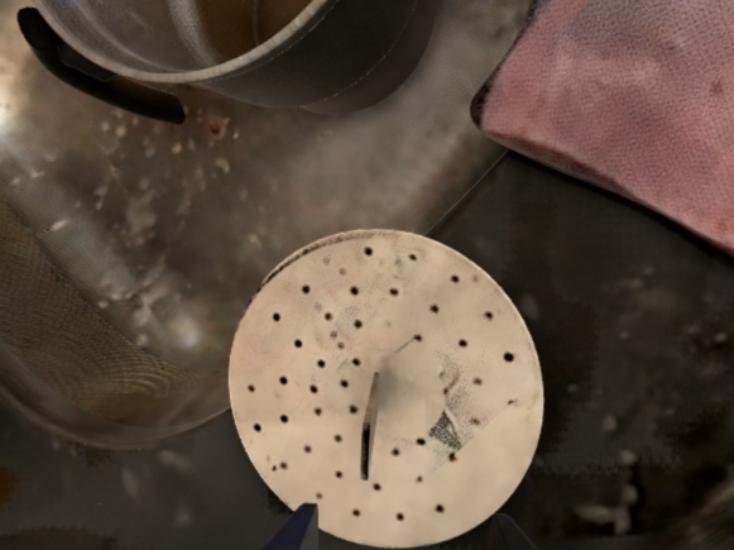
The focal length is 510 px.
Is the point at [44, 56] rightward of where the gripper currently is?
(1) Yes (2) No
Answer:
(2) No
Is the pink sponge on the left or right of the gripper as seen in the photo?
(1) right (2) left
Answer:
(1) right
What's the forward offset of the perforated steamer disc from the fingertips along the tool axis?
(1) 1.1 centimetres (2) 8.2 centimetres (3) 2.1 centimetres (4) 4.2 centimetres
Answer:
(2) 8.2 centimetres
Project the fingertip-to-pink sponge vector onto the approach axis: how long is it?
(1) 30.9 centimetres (2) 3.4 centimetres (3) 7.1 centimetres (4) 14.9 centimetres
Answer:
(3) 7.1 centimetres
Along the approach vector, what's the offset from the TCP to the point at [44, 56]?
(1) 13.6 centimetres (2) 23.9 centimetres
Answer:
(1) 13.6 centimetres
